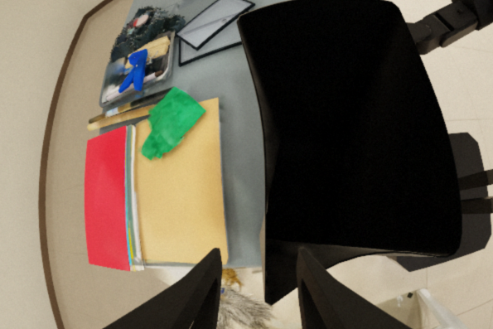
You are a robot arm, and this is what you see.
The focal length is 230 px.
the tan rectangular board at pixel (x=171, y=209) depth from viewpoint	19.7 inches
pixel (x=363, y=123) or pixel (x=377, y=147) nearest fingertips	pixel (x=377, y=147)
horizontal and vertical TCP correction for pixel (x=177, y=257)	7.7 inches left, 11.2 inches down
tool tip to pixel (x=177, y=257) along axis	11.0 inches
sideways offset of the tan rectangular board at pixel (x=171, y=209) from fingertips	8.3 inches left
